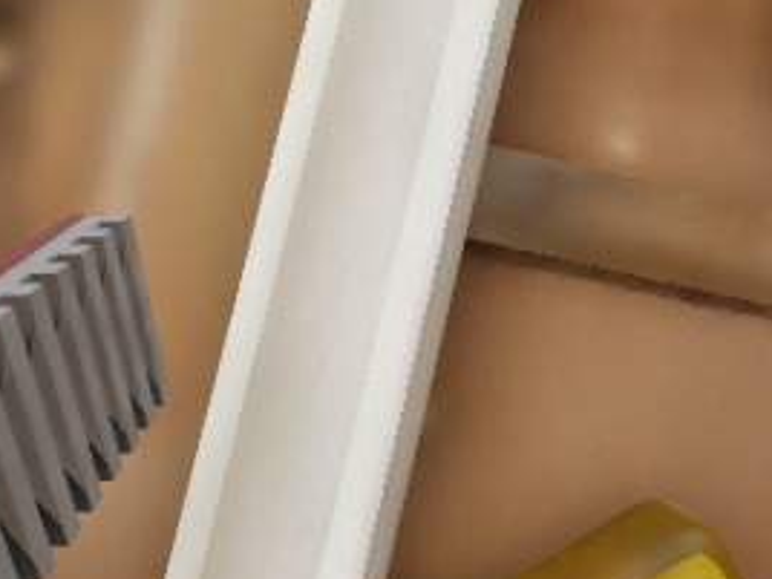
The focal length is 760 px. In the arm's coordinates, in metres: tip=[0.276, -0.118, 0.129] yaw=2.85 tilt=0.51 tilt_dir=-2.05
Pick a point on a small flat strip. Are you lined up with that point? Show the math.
Small flat strip: pixel (724, 234)
Where the gripper would land: (459, 321)
Gap right in the image ≈ 0.051 m
Gap up in the image ≈ 0.015 m
Image right, in the arm's axes = (cos(yaw), sin(yaw)) = (cos(2.85), sin(2.85)) = (-0.958, 0.287)
Image up, in the arm's axes = (-sin(yaw), cos(yaw)) = (-0.287, -0.958)
Move = gap right × image right + gap up × image up = 0.051 × (-0.958, 0.287) + 0.015 × (-0.287, -0.958) = (-0.053, 0.000) m
Goal = tip + move = (0.276, -0.118) + (-0.053, 0.000) = (0.223, -0.118) m
Length of the move = √((-0.053)² + 0.000²) = 0.053 m
Lined up (within 0.02 m)? 0.053 ≥ 0.02, so no
